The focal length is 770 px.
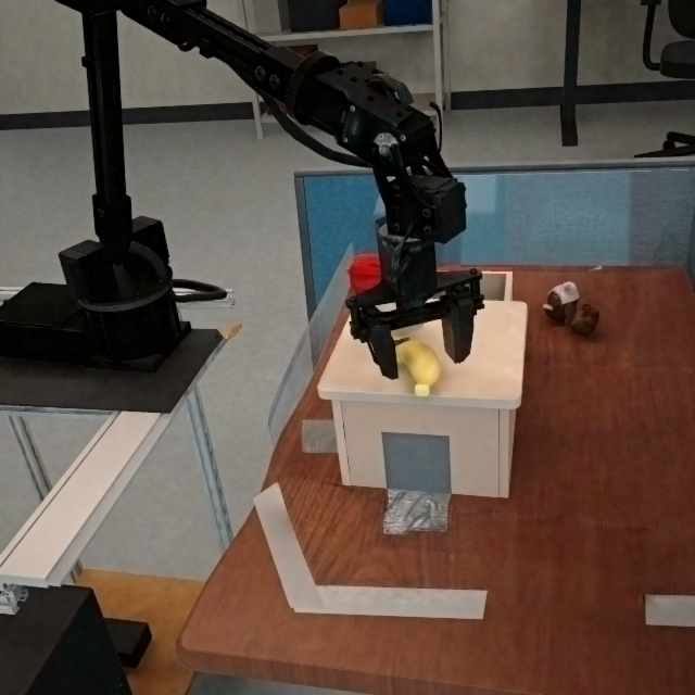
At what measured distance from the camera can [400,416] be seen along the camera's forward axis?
0.589 metres

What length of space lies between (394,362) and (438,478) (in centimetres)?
11.8

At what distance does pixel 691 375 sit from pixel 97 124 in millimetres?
585

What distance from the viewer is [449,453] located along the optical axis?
0.596m

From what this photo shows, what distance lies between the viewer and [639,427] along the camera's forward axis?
0.666m

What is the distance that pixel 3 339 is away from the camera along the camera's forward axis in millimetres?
800

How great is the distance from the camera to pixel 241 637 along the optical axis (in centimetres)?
51.7

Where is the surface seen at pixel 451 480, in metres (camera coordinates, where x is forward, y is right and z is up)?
(0.611, 0.082, -0.105)

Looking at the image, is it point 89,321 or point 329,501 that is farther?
point 89,321

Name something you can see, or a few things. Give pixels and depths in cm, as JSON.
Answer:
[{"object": "brown plush monkey", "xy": [569, 298], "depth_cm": 81.8}, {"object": "yellow banana", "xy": [424, 374], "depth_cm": 55.4}]

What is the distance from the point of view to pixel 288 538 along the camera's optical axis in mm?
593

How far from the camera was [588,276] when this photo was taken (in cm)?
91.9

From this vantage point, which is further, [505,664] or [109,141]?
[109,141]

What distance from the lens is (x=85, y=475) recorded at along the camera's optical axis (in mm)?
645

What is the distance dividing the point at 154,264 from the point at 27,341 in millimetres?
160

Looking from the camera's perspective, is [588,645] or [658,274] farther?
[658,274]

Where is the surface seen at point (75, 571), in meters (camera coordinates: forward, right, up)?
(1.327, -0.467, -0.385)

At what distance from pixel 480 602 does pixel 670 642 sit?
11.9cm
